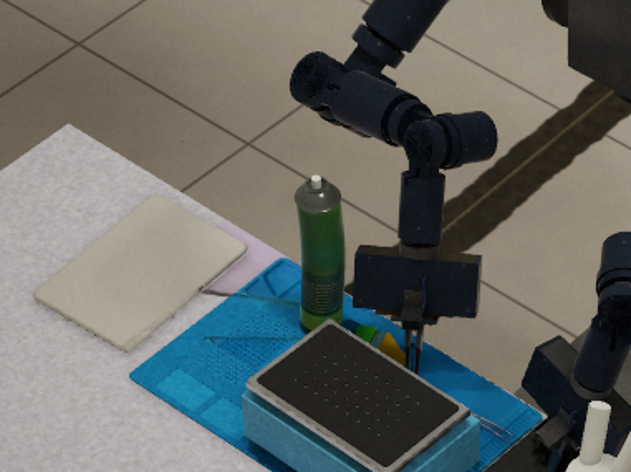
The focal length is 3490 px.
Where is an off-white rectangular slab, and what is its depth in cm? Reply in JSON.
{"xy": [164, 270], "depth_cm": 468.8}
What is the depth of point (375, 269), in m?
4.469
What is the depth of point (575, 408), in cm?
426.0
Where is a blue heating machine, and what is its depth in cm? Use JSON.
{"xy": [358, 421], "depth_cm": 433.8}
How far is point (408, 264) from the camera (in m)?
4.463
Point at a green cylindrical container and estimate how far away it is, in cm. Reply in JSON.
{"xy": [327, 300], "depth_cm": 455.2}
